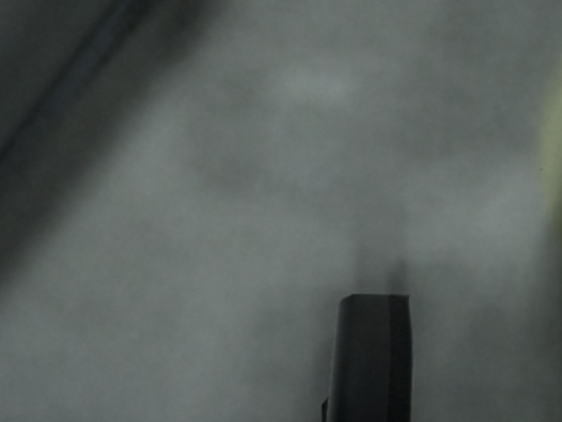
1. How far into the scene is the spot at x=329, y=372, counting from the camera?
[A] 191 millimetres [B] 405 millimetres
[A] 191 millimetres
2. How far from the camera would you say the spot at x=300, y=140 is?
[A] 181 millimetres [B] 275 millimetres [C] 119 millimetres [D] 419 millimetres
[A] 181 millimetres
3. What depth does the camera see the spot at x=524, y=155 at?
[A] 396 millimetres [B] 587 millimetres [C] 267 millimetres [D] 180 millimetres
[D] 180 millimetres
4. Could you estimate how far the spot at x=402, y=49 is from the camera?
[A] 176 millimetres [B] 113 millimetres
[A] 176 millimetres
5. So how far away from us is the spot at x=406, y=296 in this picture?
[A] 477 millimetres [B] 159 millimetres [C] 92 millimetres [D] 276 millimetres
[B] 159 millimetres
